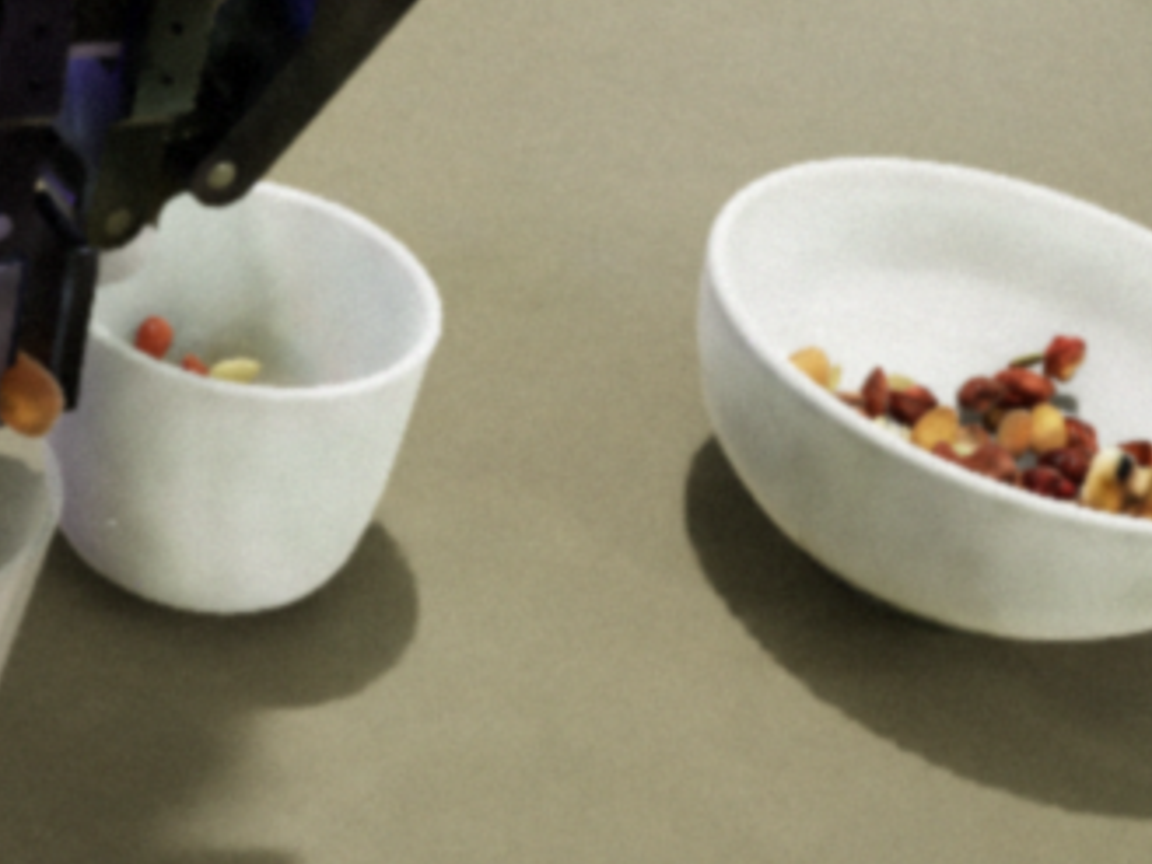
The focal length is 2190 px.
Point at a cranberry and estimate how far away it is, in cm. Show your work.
Pixel: (1073, 358)
Endpoints: (963, 412), (1085, 354)
Apparent size = √((1085 − 963)² + (412 − 354)²) = 135 px
Physical size ≈ 3.6 cm
Distance from the camera = focal length × physical size / apparent size = 2190 × 3.6 / 135 = 58.4 cm
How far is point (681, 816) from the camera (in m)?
0.49
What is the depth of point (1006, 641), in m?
0.56
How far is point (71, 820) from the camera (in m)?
0.46
